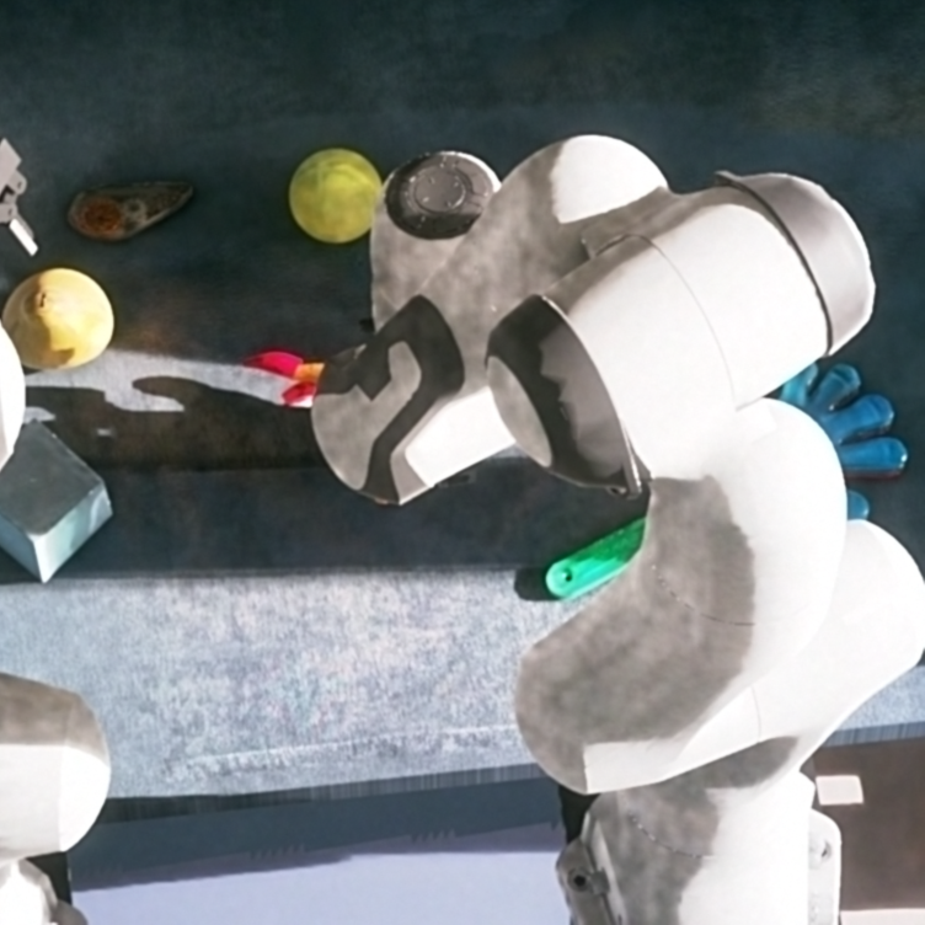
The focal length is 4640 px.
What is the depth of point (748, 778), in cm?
283.1
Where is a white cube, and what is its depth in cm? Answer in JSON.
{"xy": [43, 476], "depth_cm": 314.2}
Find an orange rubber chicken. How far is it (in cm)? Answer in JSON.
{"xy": [299, 374], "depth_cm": 321.0}
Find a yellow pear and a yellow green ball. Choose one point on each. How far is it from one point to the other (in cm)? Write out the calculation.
Yellow pear: pixel (79, 316), depth ≈ 319.9 cm
Yellow green ball: pixel (348, 198), depth ≈ 324.3 cm
Gap in the image plane ≈ 20.4 cm
Depth gap = 324.3 - 319.9 = 4.4 cm
Straight-line distance = sqrt(gap in the image plane^2 + depth gap^2) = sqrt(20.4^2 + 4.4^2) = 20.9 cm
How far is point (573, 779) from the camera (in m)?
2.731
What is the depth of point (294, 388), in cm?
316.7
